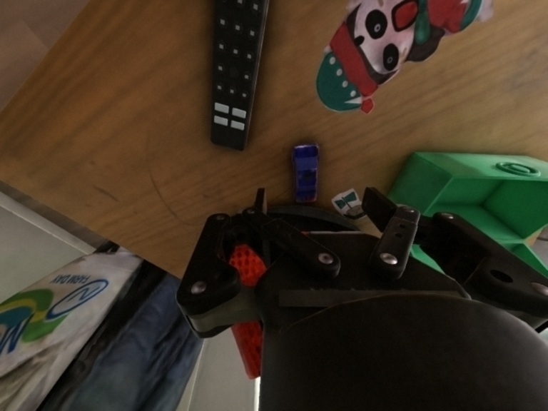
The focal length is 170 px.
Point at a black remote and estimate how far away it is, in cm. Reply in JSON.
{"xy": [234, 108], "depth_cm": 14.2}
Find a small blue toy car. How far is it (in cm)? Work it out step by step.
Position in the image: (310, 157)
Opposite edges: (293, 172), (317, 172)
Size in the image = 317 - 293 = 24 px
Actual size ≈ 2.4 cm
Depth = focal length · actual size / size in the image = 170 · 2.4 / 24 = 17.0 cm
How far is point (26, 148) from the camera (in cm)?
17.6
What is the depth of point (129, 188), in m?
0.210
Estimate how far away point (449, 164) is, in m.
0.159
